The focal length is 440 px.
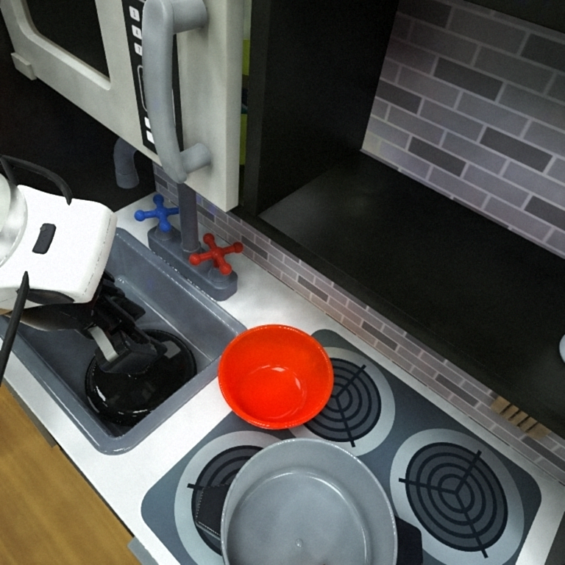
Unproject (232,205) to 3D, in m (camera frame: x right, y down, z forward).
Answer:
(-0.033, -0.051, 0.294)

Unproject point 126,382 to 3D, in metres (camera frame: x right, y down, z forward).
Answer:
(-0.170, 0.109, 0.487)

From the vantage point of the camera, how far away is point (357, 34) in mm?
263

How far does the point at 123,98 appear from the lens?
30.5cm

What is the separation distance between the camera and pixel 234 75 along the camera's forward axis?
22.8 cm

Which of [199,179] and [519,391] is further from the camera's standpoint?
[199,179]

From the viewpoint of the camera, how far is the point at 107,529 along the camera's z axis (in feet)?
2.65

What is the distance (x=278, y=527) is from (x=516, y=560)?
19.7cm

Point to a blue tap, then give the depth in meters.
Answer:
(160,214), 0.510 meters

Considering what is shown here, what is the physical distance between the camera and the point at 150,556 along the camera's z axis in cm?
38.5

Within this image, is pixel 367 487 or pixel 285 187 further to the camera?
pixel 367 487

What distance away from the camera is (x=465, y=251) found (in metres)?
0.29

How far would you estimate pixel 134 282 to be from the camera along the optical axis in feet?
1.95

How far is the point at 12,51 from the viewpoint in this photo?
394 millimetres

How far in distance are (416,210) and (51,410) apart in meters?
0.36

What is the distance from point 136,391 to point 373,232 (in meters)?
0.33

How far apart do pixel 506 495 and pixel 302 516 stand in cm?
18.6

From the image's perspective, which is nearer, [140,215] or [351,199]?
[351,199]

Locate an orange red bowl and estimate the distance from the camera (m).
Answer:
[271,374], 0.451 m
